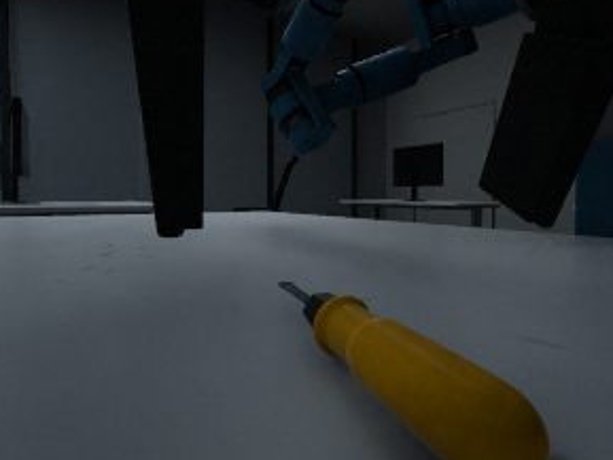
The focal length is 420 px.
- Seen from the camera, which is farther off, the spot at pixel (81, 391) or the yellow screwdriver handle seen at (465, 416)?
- The spot at pixel (81, 391), I'd say.
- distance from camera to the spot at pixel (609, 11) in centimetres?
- It's about 7.4 centimetres away.
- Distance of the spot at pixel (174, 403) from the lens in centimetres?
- Somewhere near 11.0 centimetres.
